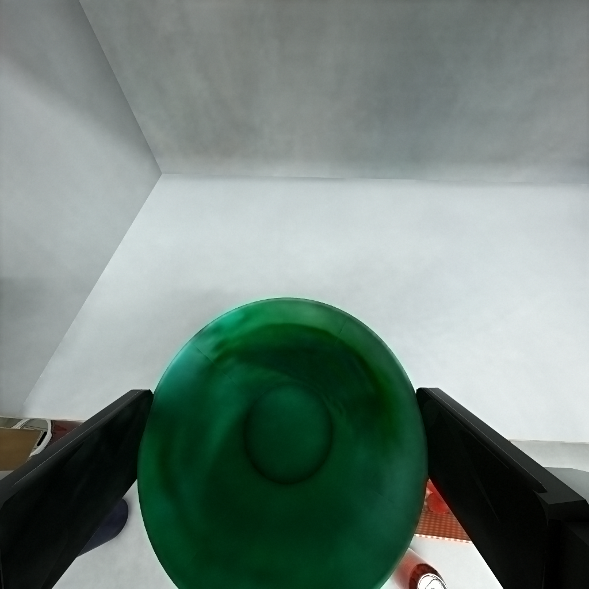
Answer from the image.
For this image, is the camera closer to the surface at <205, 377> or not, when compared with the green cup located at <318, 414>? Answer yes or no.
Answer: yes
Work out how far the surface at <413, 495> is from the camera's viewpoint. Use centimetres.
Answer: I'd say 6.1 cm.
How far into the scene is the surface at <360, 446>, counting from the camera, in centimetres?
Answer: About 9.8 cm.
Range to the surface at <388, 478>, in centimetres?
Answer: Maybe 7.3 cm.
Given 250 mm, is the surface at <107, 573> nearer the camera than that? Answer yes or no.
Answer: no
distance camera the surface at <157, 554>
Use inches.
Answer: It's 2.1 in away.
